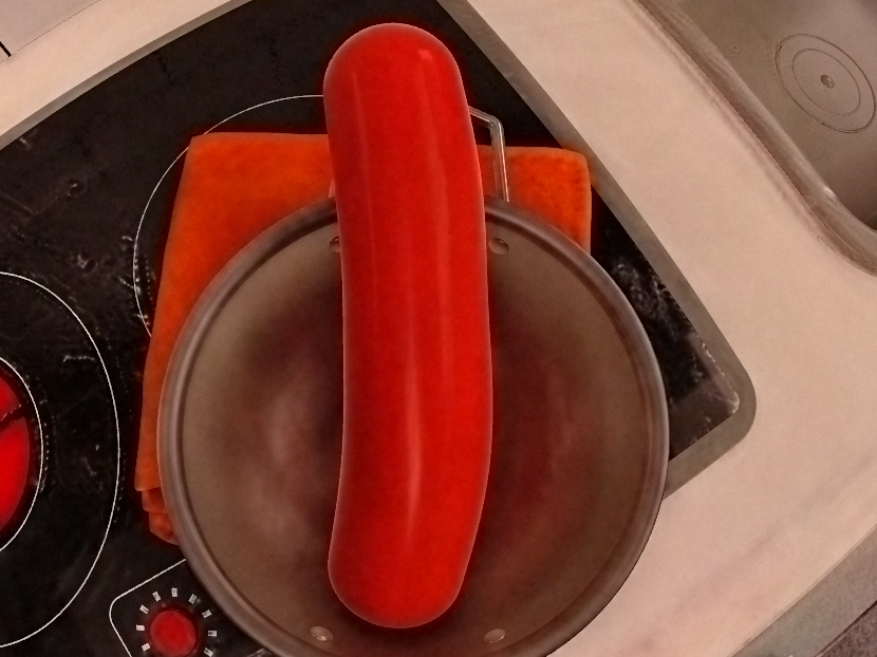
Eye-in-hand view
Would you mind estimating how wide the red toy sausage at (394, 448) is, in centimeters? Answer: Somewhere near 2.5 cm.
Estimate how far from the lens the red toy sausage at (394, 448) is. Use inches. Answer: Maybe 4.3 in.
